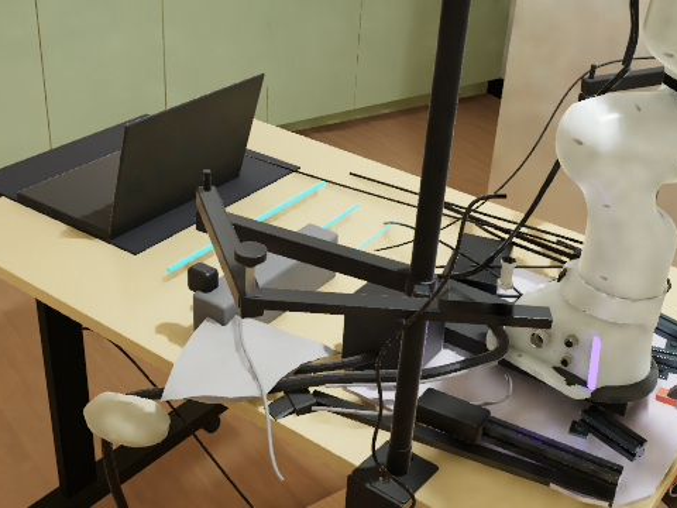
which nearer the black laptop computer at (216, 129) or the surface at (457, 404):
surface at (457, 404)
the surface at (234, 191) distance to camera (meters):
1.74
range the black laptop computer at (216, 129) to the surface at (234, 191) (meters):
0.15
